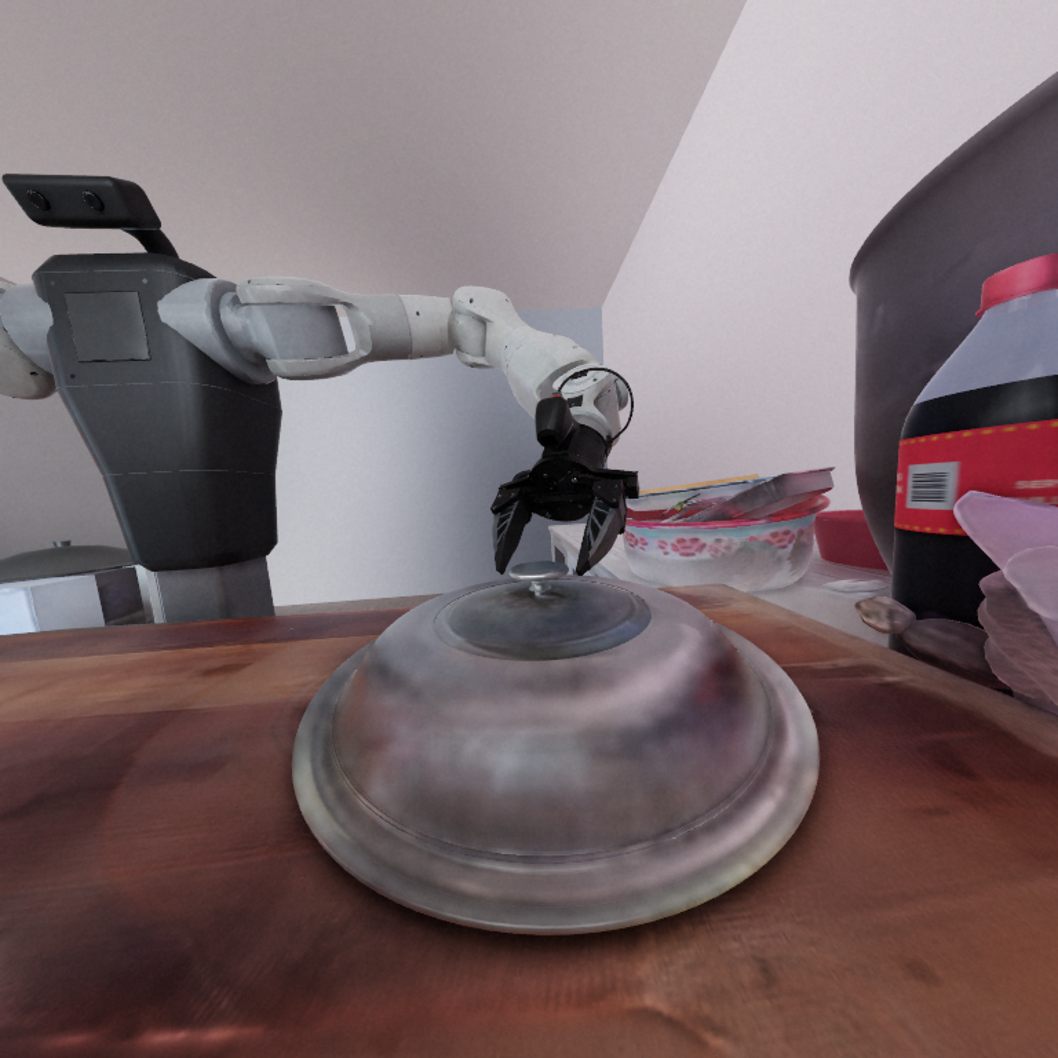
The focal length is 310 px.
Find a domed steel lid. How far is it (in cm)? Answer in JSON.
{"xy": [502, 756], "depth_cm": 13.6}
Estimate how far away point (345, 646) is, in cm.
32.3
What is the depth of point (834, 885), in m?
0.110
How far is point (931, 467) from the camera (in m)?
0.241
